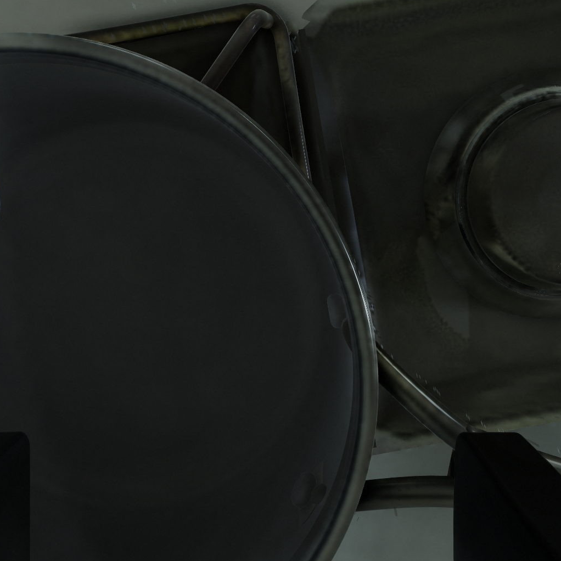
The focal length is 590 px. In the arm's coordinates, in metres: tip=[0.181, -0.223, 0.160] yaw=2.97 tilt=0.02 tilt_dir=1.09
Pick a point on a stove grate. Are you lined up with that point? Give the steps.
Stove grate: pixel (256, 13)
Spot straight below the gripper: (269, 354)
Error right in the image ≈ -0.009 m
Error up in the image ≈ 0.107 m
Image right, in the arm's axes = (cos(yaw), sin(yaw)) = (cos(2.97), sin(2.97)) = (-0.985, 0.171)
Image up, in the arm's axes = (-sin(yaw), cos(yaw)) = (-0.171, -0.985)
Move = error right * image right + error up * image up = -0.009 * (-0.985, 0.171) + 0.107 * (-0.171, -0.985) = (-0.009, -0.107) m
New position = tip + move = (0.181, -0.223) + (-0.009, -0.107) = (0.172, -0.330) m
Distance to move = sqrt((-0.009)^2 + (-0.107)^2) = 0.107 m
Lined up (within 0.02 m)? 0.107 >= 0.02, so no
